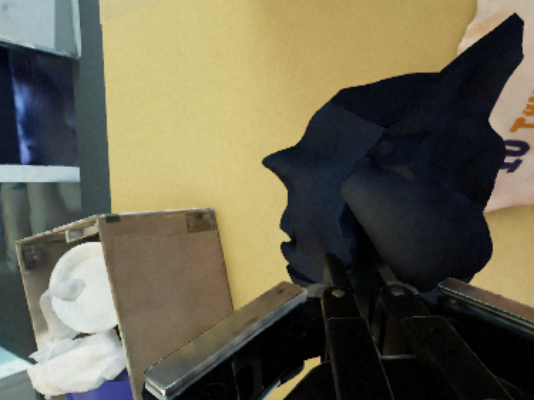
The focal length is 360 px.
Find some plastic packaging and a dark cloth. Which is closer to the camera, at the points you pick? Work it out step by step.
Plastic packaging: pixel (71, 292), depth ≈ 68.8 cm
Dark cloth: pixel (390, 170), depth ≈ 15.2 cm
Compare the depths: 15.2 < 68.8
Answer: dark cloth
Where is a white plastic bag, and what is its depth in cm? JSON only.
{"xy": [81, 376], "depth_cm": 64.0}
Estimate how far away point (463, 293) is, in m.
0.12
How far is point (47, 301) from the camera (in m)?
0.68
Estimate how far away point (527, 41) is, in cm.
41.9
